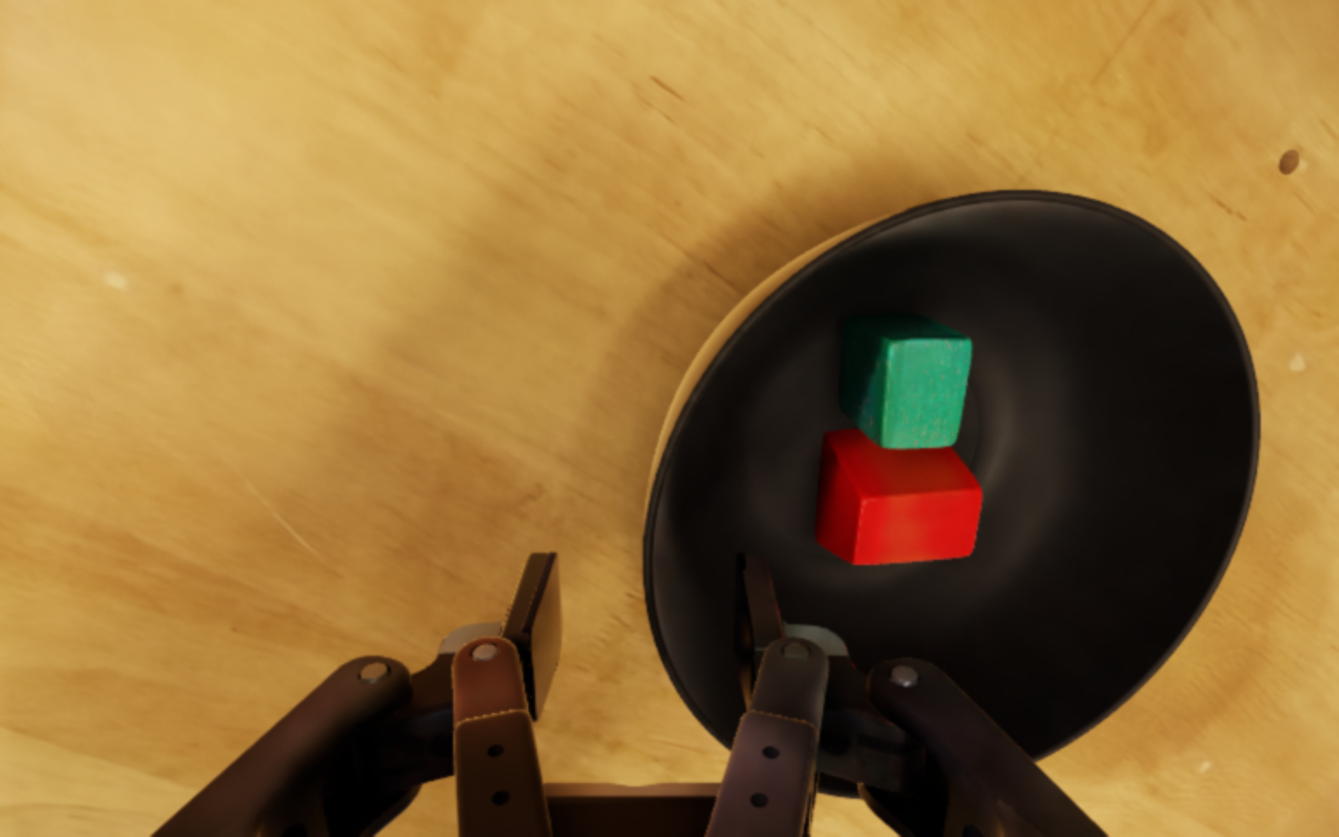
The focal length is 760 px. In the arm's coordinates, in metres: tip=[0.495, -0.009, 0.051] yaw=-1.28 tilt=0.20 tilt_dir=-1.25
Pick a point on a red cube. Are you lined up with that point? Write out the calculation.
Red cube: at (888, 499)
Going straight down, the gripper lands at: (644, 575)
Gap right in the picture ≈ 0.075 m
Gap up in the picture ≈ 0.007 m
Picture right, in the arm's axes = (cos(yaw), sin(yaw)) = (cos(-1.28), sin(-1.28)) = (0.287, -0.958)
Picture up, in the arm's axes = (-sin(yaw), cos(yaw)) = (0.958, 0.287)
Move = gap right × picture right + gap up × picture up = 0.075 × (0.287, -0.958) + 0.007 × (0.958, 0.287) = (0.028, -0.070) m
Target = tip + move = (0.495, -0.009) + (0.028, -0.070) = (0.523, -0.079) m
Distance to move = √(0.028² + (-0.070)²) = 0.075 m
Lined up (within 0.02 m)? 0.075 ≥ 0.02, so no
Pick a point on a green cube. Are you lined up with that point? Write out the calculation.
Green cube: at (912, 379)
Going straight down, the gripper lands at: (644, 575)
Gap right in the picture ≈ 0.079 m
Gap up in the picture ≈ 0.043 m
Picture right, in the arm's axes = (cos(yaw), sin(yaw)) = (cos(-1.28), sin(-1.28)) = (0.287, -0.958)
Picture up, in the arm's axes = (-sin(yaw), cos(yaw)) = (0.958, 0.287)
Move = gap right × picture right + gap up × picture up = 0.079 × (0.287, -0.958) + 0.043 × (0.958, 0.287) = (0.064, -0.063) m
Target = tip + move = (0.495, -0.009) + (0.064, -0.063) = (0.559, -0.072) m
Distance to move = √(0.064² + (-0.063)²) = 0.090 m
Lined up (within 0.02 m)? 0.090 ≥ 0.02, so no
